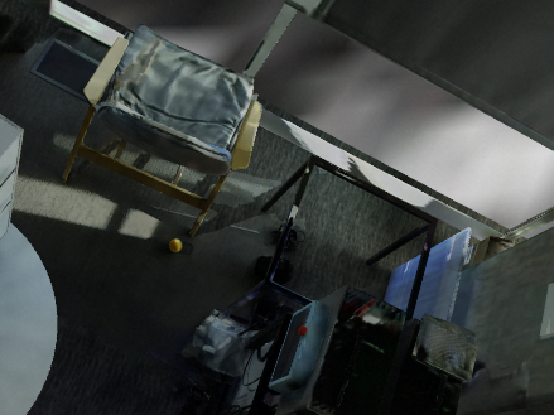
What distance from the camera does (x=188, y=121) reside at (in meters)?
3.410

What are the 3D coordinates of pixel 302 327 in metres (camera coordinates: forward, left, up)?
(2.497, -0.084, -0.400)

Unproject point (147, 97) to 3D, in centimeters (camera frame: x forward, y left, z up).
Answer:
(336.5, 58.8, 49.7)

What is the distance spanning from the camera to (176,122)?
3393 millimetres

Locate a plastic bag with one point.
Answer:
(223, 358)

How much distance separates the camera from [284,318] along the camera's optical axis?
2.870 metres

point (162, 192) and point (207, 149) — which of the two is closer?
point (207, 149)

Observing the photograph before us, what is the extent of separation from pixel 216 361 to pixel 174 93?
1.231m

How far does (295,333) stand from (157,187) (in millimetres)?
1231

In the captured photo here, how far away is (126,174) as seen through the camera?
347.4 centimetres

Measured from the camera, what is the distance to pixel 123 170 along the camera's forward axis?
136.37 inches

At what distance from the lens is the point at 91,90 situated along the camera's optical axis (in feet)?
10.170

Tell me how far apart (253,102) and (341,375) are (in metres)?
1.430

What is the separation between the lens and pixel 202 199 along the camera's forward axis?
3.535m

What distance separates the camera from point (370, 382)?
8.046 ft

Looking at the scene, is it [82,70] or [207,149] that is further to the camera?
[82,70]

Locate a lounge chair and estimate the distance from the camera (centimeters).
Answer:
(187, 96), 343.9 centimeters

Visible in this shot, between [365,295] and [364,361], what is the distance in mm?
225
